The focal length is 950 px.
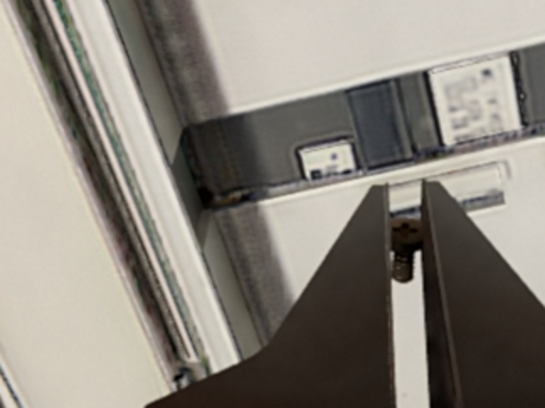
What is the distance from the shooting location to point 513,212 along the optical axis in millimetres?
145

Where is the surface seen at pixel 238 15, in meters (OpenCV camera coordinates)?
(-0.005, -0.026, 0.131)

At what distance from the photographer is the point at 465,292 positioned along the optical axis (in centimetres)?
5.6

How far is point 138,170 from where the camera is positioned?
0.130 m

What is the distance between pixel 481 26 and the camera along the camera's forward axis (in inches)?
5.10

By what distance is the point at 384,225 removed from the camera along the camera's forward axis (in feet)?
0.221

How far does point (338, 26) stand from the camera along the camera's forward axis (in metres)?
0.131

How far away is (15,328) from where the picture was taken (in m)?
0.139

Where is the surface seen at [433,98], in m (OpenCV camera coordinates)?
(0.024, -0.016, 0.139)

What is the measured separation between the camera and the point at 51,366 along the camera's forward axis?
142 mm

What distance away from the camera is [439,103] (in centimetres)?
13.8
